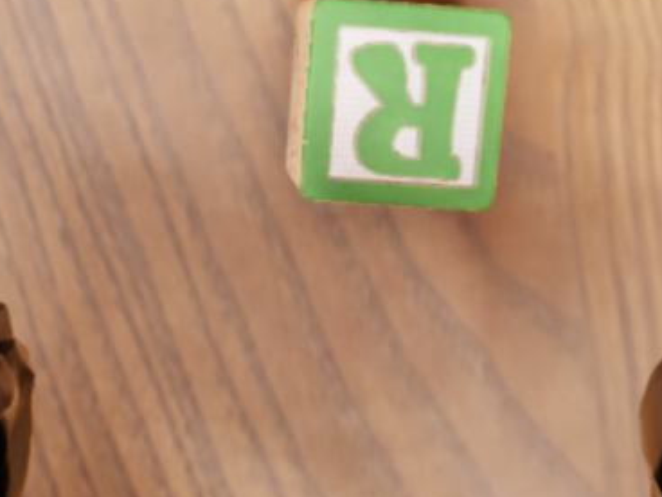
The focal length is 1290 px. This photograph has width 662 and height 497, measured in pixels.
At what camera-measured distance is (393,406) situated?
0.752 ft

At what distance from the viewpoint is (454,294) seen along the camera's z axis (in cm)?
22.7

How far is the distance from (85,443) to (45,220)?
4.0 centimetres

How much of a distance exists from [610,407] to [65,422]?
0.320ft

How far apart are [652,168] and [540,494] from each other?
62 mm

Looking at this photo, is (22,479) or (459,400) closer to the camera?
(22,479)

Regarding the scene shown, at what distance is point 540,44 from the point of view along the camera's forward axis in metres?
0.221

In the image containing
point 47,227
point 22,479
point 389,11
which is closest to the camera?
point 22,479

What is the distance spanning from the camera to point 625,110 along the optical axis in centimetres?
22.4

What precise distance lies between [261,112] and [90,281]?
0.041 m

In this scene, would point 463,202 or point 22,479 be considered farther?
point 463,202

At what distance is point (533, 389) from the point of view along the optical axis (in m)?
0.231

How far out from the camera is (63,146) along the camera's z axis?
0.215 metres

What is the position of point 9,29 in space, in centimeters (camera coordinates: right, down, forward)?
(-5.3, -3.6, 21.1)

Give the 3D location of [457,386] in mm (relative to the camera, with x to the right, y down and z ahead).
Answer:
(23, 25, 230)

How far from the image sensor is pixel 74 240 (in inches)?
8.59

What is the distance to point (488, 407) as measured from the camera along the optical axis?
23.1cm
